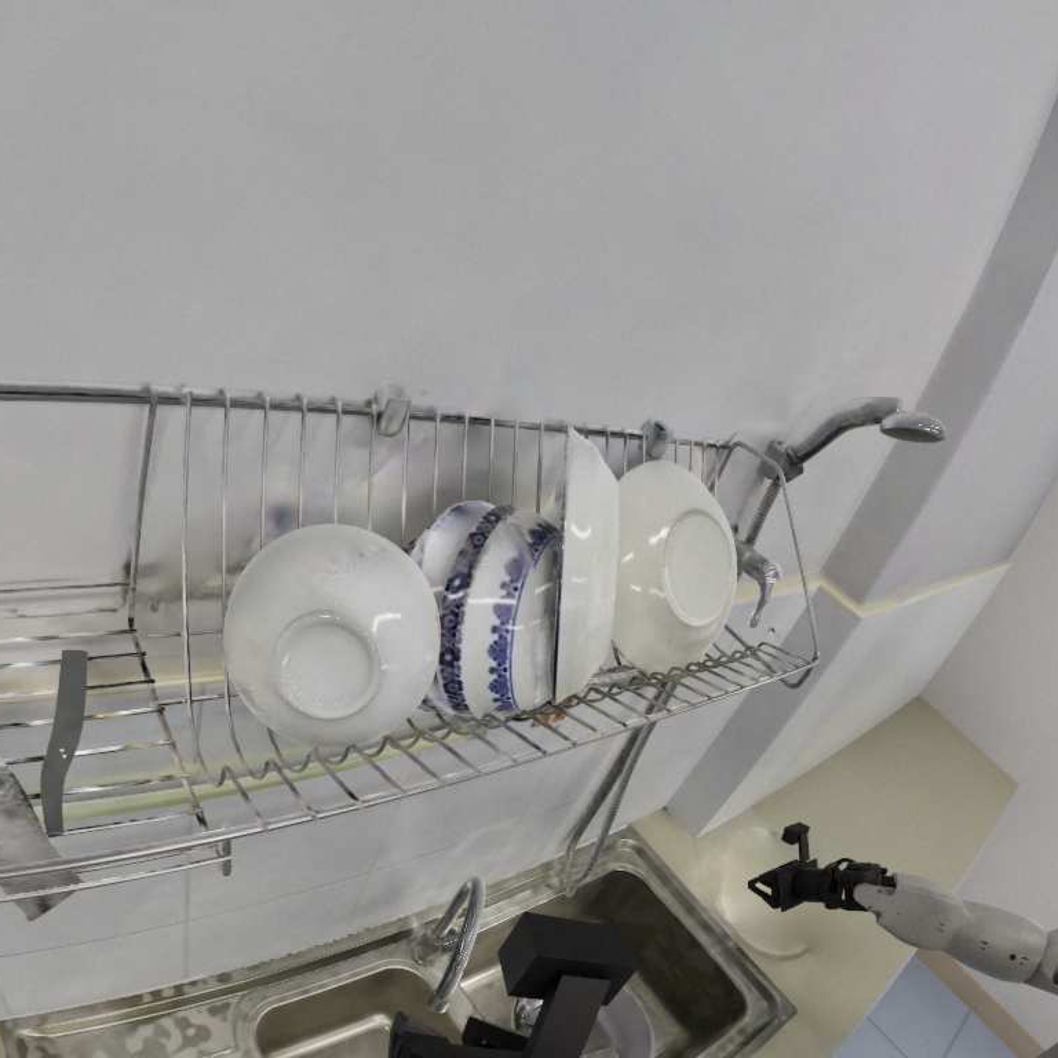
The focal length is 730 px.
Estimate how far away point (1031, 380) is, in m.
1.114
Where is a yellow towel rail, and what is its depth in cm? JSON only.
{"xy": [92, 806], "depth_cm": 46.3}
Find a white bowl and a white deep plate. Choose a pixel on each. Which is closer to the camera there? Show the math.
White bowl: pixel (367, 642), depth ≈ 36.9 cm
White deep plate: pixel (591, 547), depth ≈ 44.4 cm
Compare the depths: 36.9 < 44.4
Closer to the camera: white bowl
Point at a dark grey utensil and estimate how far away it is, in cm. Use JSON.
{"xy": [66, 701], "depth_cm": 35.7}
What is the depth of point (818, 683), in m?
1.209
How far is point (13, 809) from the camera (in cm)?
28.2
